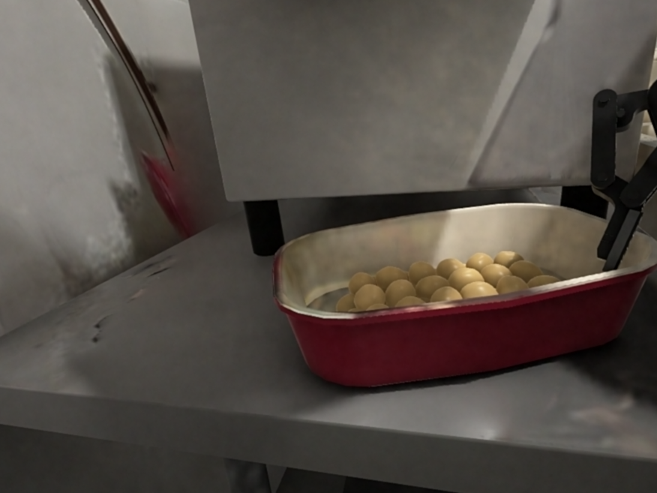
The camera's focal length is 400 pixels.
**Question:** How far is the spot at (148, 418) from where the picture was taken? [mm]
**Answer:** 260 mm

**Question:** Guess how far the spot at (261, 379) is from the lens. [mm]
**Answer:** 262 mm

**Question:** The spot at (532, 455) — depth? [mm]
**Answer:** 190 mm

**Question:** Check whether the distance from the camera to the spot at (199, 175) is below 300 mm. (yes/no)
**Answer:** No

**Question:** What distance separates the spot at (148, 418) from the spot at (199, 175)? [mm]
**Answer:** 538 mm

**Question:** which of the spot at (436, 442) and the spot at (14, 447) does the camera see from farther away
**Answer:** The spot at (14, 447)

